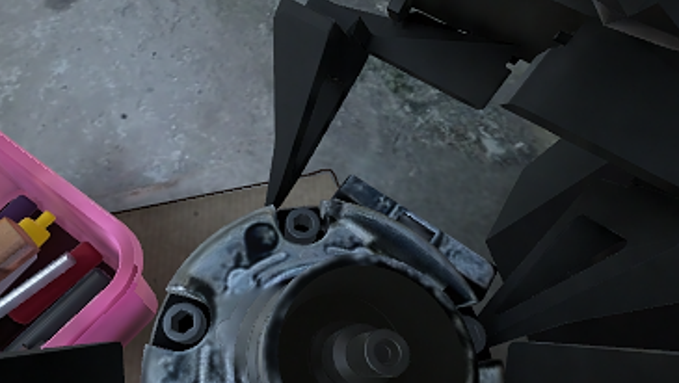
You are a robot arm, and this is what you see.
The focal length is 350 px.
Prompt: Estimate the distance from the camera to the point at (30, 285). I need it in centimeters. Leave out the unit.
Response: 20.0

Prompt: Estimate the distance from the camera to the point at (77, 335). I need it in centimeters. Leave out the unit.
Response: 14.0

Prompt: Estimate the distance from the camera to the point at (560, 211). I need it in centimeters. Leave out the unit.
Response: 25.5

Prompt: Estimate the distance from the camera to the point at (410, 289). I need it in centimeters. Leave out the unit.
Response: 7.9

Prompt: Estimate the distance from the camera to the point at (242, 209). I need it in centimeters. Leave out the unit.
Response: 31.6

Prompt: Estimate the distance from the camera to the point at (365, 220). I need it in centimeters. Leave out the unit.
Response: 12.7

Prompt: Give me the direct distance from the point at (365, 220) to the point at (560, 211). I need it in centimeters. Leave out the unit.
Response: 17.6

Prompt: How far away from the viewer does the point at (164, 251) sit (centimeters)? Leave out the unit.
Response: 27.7

